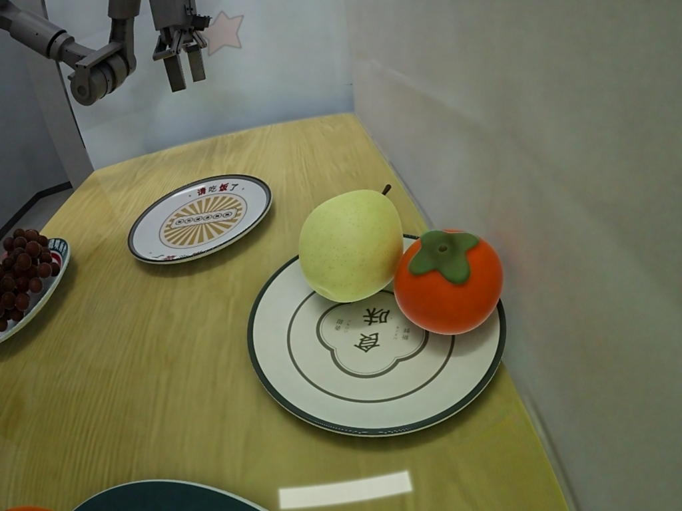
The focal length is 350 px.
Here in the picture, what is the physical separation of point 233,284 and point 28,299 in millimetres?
240

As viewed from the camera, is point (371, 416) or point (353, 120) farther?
point (353, 120)

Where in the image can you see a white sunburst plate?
(158, 229)

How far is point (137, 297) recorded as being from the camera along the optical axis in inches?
11.59

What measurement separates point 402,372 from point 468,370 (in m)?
0.04

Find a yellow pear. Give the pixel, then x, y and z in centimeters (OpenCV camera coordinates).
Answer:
(366, 251), at (1.6, -0.3, 21.5)

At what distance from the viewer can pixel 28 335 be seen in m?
0.26

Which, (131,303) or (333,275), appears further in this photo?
(131,303)

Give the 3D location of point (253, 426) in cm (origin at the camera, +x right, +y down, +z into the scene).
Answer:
(-5.4, 10.5, 19.2)

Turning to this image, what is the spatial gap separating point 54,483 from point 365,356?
250 millimetres

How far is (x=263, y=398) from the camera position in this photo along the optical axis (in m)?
0.21

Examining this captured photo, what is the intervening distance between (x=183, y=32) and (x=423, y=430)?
1.881ft

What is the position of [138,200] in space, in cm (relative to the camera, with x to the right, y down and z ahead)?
(-30.9, -8.4, 46.4)

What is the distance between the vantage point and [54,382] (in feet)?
0.71

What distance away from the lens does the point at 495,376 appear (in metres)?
0.20

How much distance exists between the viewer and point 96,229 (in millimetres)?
414

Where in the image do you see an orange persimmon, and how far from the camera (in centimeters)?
(447, 265), 19.4 centimeters

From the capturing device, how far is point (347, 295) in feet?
0.75

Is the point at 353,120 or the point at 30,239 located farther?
the point at 353,120

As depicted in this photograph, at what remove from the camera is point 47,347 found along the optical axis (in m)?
0.25
